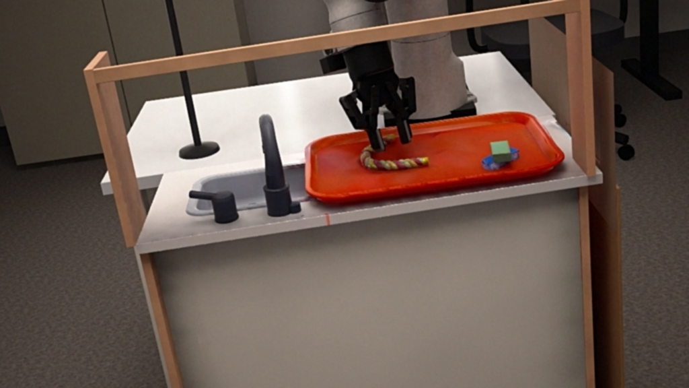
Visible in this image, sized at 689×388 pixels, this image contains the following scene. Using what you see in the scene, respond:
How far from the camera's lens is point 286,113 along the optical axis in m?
1.940

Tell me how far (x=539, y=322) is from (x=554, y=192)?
0.753 feet

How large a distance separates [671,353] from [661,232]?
0.674m

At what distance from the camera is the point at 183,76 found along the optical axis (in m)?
1.717

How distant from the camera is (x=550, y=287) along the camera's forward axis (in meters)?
1.491

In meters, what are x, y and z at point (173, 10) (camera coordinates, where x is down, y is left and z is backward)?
(-0.333, 0.311, -1.673)

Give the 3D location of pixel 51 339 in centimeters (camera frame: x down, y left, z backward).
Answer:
(42.7, 85.9, -270.3)

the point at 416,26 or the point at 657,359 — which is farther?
the point at 657,359

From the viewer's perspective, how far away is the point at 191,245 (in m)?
1.401

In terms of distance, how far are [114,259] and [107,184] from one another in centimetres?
154.4

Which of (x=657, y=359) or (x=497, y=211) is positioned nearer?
(x=497, y=211)

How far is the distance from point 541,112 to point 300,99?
55.7 centimetres

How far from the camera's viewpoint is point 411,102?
151.3 cm

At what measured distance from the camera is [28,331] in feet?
9.083

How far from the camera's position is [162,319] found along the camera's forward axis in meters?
1.449

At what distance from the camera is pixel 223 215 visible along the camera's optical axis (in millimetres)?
1415

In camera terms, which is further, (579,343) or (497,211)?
(579,343)
